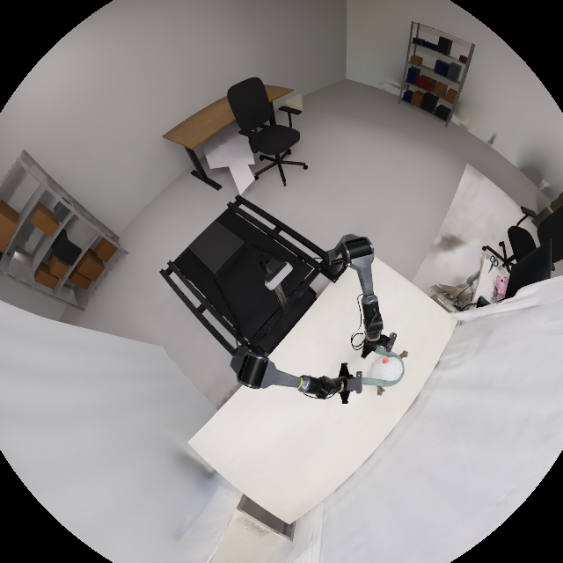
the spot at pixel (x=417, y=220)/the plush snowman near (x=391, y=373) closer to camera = the plush snowman near (x=391, y=373)
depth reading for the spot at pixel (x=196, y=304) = 198 cm
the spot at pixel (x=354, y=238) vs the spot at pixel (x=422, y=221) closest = the spot at pixel (x=354, y=238)
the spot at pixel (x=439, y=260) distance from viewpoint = 184 cm
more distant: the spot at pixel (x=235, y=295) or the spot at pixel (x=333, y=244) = the spot at pixel (x=333, y=244)
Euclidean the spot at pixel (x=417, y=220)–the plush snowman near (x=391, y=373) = 190 cm
